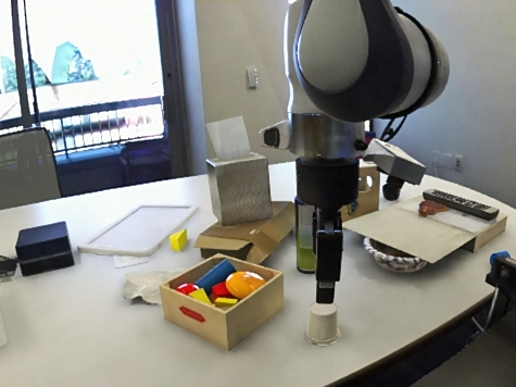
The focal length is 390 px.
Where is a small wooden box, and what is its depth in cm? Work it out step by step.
Position in the image: (187, 313)
Edge pixels: (160, 283), (272, 316)
Span in pixels = √((272 − 160)² + (316 − 283)²) = 117 px
Actual span ≈ 17.1 cm
Depth = focal length × actual span ÷ span in pixels = 390 × 17.1 ÷ 117 = 57.0 cm
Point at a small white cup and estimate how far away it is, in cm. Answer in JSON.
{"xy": [319, 319], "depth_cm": 47.6}
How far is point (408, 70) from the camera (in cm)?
23.9
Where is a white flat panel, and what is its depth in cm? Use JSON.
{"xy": [134, 226], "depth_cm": 99.1}
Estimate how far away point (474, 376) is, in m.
0.20
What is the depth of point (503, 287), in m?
0.25
